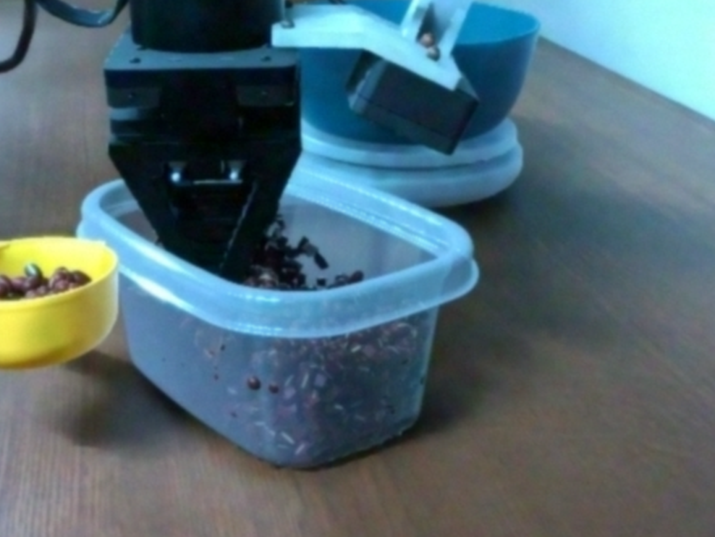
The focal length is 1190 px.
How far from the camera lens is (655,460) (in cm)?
45.5

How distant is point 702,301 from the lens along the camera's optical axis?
595mm

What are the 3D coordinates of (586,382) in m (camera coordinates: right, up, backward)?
(0.096, -0.048, -0.511)

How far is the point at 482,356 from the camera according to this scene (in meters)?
0.531

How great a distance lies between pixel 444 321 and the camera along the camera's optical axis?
56.6 centimetres

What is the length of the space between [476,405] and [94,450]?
0.153m

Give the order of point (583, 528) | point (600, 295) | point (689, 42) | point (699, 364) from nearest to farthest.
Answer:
point (583, 528) < point (699, 364) < point (600, 295) < point (689, 42)

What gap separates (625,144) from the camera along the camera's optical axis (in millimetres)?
857

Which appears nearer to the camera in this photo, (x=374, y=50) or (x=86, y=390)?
(x=374, y=50)

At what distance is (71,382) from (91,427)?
0.133 feet

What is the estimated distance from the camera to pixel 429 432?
46.8 centimetres

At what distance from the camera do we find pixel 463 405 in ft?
1.606

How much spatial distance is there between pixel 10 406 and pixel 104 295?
0.101m

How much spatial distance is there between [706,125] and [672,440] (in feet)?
1.634

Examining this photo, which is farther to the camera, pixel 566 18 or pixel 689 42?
pixel 566 18

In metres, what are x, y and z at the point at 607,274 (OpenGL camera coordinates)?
(0.129, -0.003, -0.626)

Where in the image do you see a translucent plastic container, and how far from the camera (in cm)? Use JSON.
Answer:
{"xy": [156, 312], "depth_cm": 45.9}

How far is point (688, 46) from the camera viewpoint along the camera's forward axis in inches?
37.64
